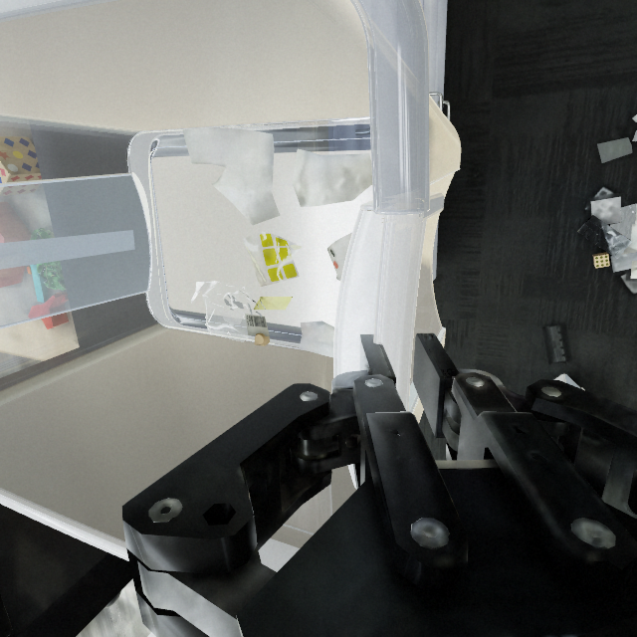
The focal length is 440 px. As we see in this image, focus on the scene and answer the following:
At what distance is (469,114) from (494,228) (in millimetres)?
306

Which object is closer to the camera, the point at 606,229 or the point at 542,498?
the point at 542,498

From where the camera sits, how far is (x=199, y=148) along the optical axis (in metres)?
0.462

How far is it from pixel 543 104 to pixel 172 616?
1.303 meters

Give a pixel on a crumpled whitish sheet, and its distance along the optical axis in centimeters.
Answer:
[352,180], 41.2 centimeters

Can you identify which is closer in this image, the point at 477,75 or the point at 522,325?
the point at 477,75

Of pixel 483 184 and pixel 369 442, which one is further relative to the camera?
pixel 483 184

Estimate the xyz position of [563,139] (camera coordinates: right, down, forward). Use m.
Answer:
(0.607, -0.442, 1.093)

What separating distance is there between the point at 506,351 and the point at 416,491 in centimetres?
134.4

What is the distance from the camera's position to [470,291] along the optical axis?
1300 millimetres

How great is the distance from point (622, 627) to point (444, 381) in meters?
0.094

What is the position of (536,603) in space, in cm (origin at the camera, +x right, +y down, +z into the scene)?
(3.2, 4.1, 6.4)

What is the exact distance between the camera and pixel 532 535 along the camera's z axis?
0.075 metres

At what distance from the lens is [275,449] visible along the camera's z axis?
0.332ft

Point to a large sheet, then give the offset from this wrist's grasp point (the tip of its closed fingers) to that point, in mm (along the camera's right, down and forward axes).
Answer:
[225, 148], offset (-126, -192, 289)

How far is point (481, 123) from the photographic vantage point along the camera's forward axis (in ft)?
3.806

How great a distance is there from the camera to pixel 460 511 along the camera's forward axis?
0.082m

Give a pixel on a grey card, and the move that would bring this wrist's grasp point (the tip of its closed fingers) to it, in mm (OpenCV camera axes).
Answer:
(625,146), offset (696, -421, 875)

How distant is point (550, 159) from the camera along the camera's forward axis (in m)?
1.117

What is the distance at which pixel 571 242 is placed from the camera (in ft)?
3.777
